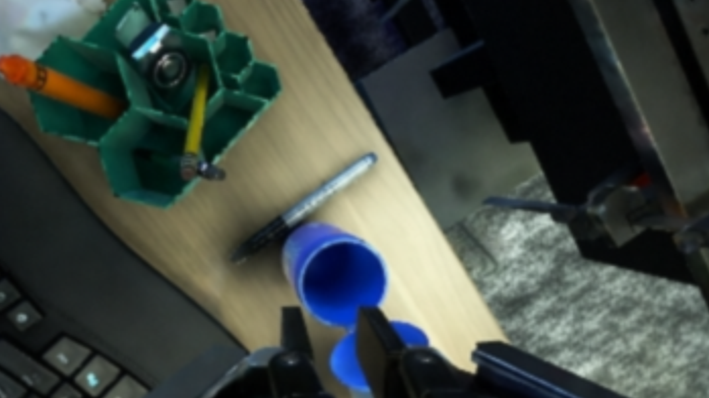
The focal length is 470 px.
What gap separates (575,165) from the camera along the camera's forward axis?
60.3cm

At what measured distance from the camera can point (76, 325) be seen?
28.7 centimetres

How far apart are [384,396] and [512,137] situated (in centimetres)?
104.4

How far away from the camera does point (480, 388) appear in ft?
0.403

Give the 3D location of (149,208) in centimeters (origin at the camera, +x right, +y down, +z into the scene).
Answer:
(-16.0, 0.7, 32.8)

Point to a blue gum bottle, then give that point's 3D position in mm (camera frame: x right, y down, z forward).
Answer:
(340, 271), at (-19, 59, 367)

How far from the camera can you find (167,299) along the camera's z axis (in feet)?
1.042

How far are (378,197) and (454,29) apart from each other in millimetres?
799

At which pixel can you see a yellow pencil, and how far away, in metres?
[202, 96], 0.280 metres

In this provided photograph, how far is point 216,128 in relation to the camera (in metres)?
0.338

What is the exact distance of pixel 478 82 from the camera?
0.943 meters

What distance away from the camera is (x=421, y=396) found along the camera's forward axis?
105 mm

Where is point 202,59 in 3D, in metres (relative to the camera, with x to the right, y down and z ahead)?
(-0.117, -0.099, 0.333)

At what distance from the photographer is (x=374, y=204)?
378 millimetres

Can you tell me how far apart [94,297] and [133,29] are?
183mm
